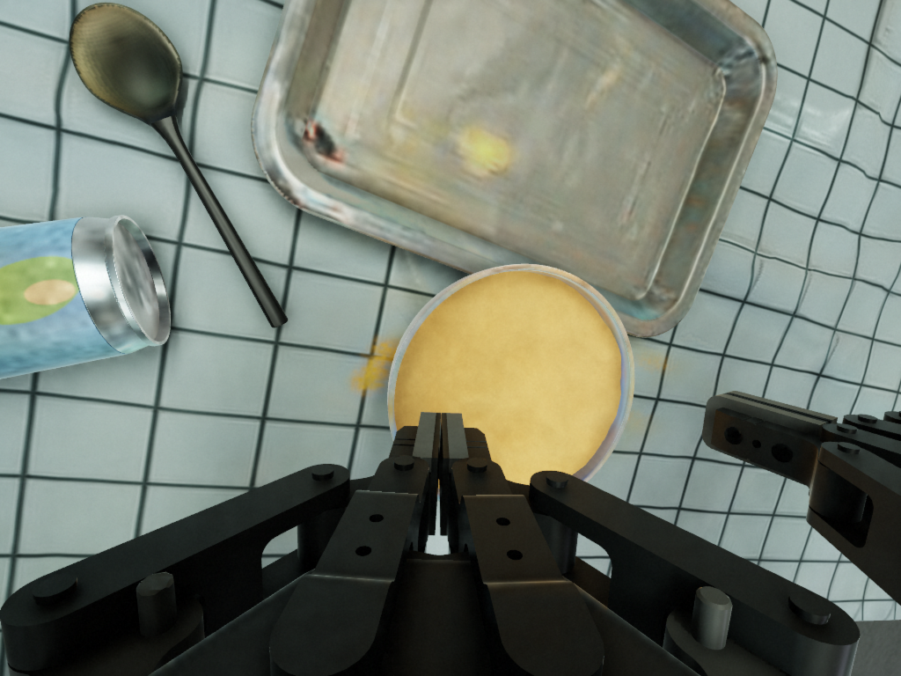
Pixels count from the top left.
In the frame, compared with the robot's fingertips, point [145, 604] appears lower.
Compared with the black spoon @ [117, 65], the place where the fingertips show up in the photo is lower.
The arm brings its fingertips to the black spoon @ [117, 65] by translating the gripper 12.9 cm to the left, 13.5 cm up and 6.4 cm forward.
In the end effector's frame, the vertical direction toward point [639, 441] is down.
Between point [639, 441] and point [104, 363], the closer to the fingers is point [104, 363].
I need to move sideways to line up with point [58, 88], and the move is 15.2 cm to the left.
